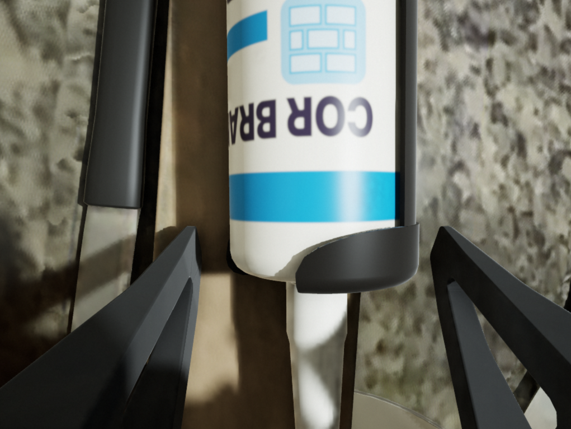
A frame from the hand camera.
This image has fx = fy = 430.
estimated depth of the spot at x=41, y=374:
7 cm
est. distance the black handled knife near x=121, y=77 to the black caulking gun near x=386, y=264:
10 cm
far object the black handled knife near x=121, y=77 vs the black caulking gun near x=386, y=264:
the black handled knife
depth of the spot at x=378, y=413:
27 cm
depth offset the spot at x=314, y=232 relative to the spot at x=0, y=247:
-5 cm
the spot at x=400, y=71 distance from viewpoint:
10 cm
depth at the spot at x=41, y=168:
14 cm
